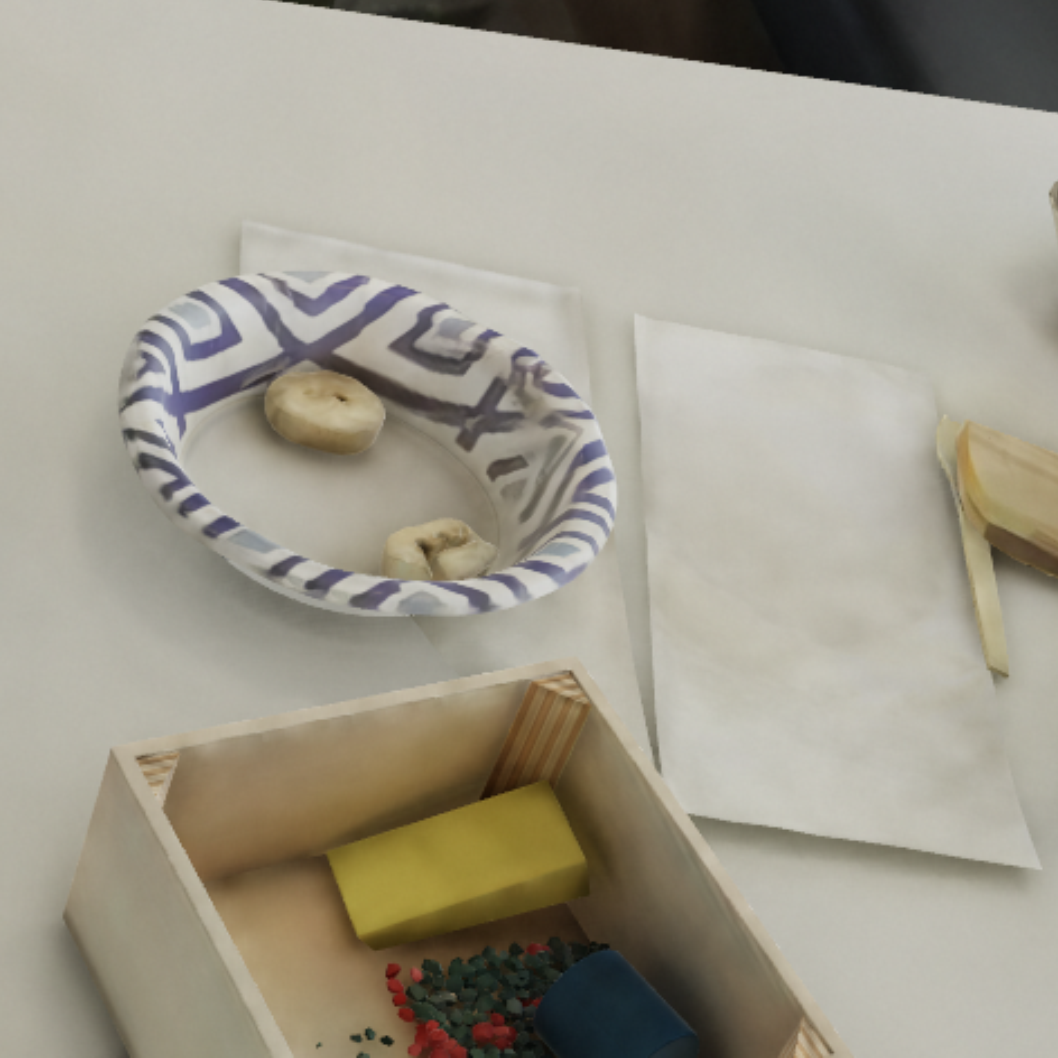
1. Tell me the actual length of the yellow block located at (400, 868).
~6.0cm
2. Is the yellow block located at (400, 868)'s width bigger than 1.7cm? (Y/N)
Y
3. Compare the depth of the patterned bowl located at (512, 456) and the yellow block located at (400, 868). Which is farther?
the patterned bowl
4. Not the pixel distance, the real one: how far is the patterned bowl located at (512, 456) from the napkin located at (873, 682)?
~13.1cm
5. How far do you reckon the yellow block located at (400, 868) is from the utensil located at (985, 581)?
~26.8cm
